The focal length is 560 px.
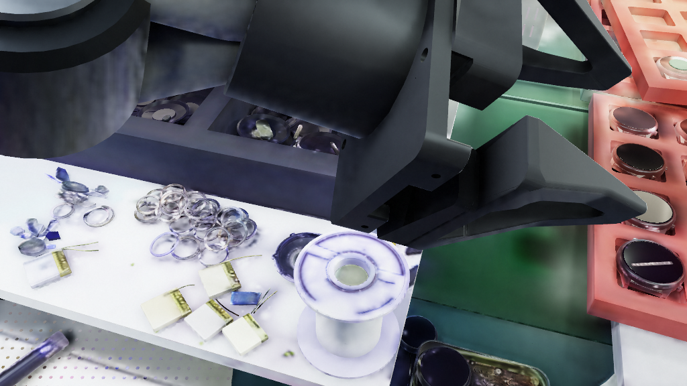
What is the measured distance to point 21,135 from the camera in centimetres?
13.7

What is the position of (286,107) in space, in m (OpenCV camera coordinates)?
(-0.017, -0.025, 0.165)

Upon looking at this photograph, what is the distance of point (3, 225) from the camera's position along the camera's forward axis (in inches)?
15.75

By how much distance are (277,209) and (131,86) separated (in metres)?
0.273

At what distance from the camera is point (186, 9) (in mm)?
135

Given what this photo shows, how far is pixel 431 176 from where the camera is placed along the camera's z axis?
144 millimetres

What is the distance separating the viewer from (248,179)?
1.329 ft

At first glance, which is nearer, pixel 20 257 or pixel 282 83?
pixel 282 83

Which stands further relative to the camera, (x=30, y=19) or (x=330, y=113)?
(x=330, y=113)

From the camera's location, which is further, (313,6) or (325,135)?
(325,135)

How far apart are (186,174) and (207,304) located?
11.4cm

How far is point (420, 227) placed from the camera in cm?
17.7

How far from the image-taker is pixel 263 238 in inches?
15.68

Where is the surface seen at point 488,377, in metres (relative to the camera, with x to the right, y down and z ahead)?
(0.104, 0.132, 0.397)

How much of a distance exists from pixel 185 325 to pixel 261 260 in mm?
67

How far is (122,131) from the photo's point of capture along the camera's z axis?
1.348 ft

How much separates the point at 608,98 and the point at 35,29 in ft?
2.159

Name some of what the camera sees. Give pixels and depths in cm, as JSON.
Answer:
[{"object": "watch", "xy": [644, 264], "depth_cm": 43.6}, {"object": "white spool", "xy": [337, 279], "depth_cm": 29.8}]
